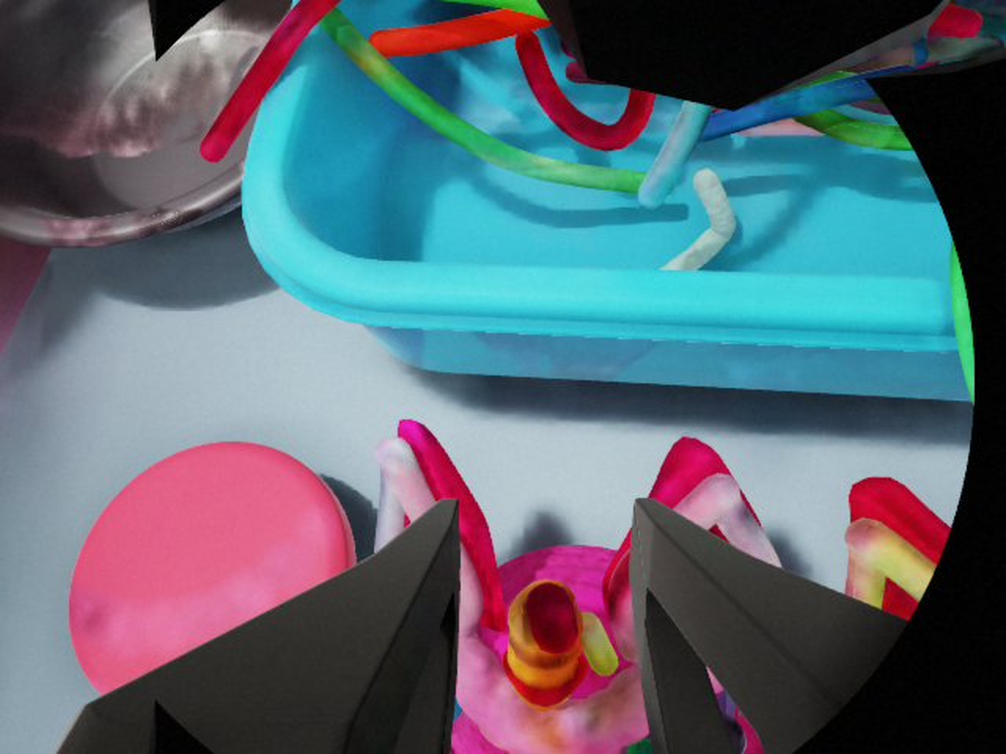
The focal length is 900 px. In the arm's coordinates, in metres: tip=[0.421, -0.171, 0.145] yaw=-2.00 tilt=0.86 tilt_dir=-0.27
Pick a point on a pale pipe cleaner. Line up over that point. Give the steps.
Pale pipe cleaner: pixel (704, 250)
Going straight down, the gripper lands at: (584, 601)
Offset right in the picture ≈ 0.034 m
Offset up in the picture ≈ 0.099 m
Picture right, in the arm's axes = (cos(yaw), sin(yaw)) = (cos(-2.00), sin(-2.00)) = (-0.416, -0.909)
Picture up, in the arm's axes = (-sin(yaw), cos(yaw)) = (0.909, -0.416)
Move = offset right · picture right + offset up · picture up = 0.034 · (-0.416, -0.909) + 0.099 · (0.909, -0.416) = (0.076, -0.072) m
New position = tip + move = (0.421, -0.171) + (0.076, -0.072) = (0.497, -0.243) m
Distance to move = √(0.076² + (-0.072)²) = 0.105 m
Lined up to begin with (within 0.02 m)? 0.105 ≥ 0.02, so no
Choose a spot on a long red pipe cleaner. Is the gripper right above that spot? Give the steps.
Long red pipe cleaner: pixel (286, 30)
Going straight down, the gripper lands at: (584, 601)
Offset right in the picture ≈ -0.064 m
Offset up in the picture ≈ 0.133 m
Picture right, in the arm's axes = (cos(yaw), sin(yaw)) = (cos(-2.00), sin(-2.00)) = (-0.416, -0.909)
Picture up, in the arm's axes = (-sin(yaw), cos(yaw)) = (0.909, -0.416)
Move = offset right · picture right + offset up · picture up = -0.064 · (-0.416, -0.909) + 0.133 · (0.909, -0.416) = (0.148, 0.003) m
New position = tip + move = (0.421, -0.171) + (0.148, 0.003) = (0.569, -0.168) m
Distance to move = √(0.148² + 0.003²) = 0.148 m
Lined up (within 0.02 m)? 0.148 ≥ 0.02, so no
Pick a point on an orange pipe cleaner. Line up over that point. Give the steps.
Orange pipe cleaner: pixel (433, 35)
Going straight down, the gripper lands at: (584, 601)
Offset right in the picture ≈ -0.033 m
Offset up in the picture ≈ 0.143 m
Picture right, in the arm's axes = (cos(yaw), sin(yaw)) = (cos(-2.00), sin(-2.00)) = (-0.416, -0.909)
Picture up, in the arm's axes = (-sin(yaw), cos(yaw)) = (0.909, -0.416)
Move = offset right · picture right + offset up · picture up = -0.033 · (-0.416, -0.909) + 0.143 · (0.909, -0.416) = (0.144, -0.029) m
New position = tip + move = (0.421, -0.171) + (0.144, -0.029) = (0.565, -0.200) m
Distance to move = √(0.144² + (-0.029)²) = 0.147 m
Lined up to begin with (within 0.02 m)? 0.147 ≥ 0.02, so no
